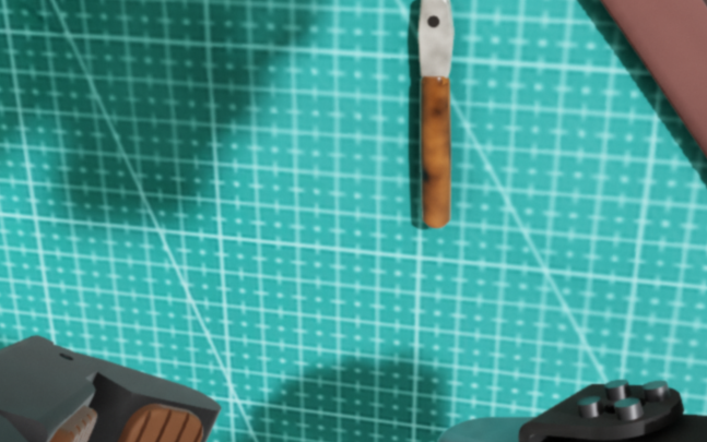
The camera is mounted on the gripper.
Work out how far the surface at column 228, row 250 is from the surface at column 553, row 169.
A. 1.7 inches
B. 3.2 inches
B

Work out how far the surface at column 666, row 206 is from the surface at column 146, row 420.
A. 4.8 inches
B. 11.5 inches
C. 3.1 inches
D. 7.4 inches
A

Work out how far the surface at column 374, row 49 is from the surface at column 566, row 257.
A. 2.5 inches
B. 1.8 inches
A

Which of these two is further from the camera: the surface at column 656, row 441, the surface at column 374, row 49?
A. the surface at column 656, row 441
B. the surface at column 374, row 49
B

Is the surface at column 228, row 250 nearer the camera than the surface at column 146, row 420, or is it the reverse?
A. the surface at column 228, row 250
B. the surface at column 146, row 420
B

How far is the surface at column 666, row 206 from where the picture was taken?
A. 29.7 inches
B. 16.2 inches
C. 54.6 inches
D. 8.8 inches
D

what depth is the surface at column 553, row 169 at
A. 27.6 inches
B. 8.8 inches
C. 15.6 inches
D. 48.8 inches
B

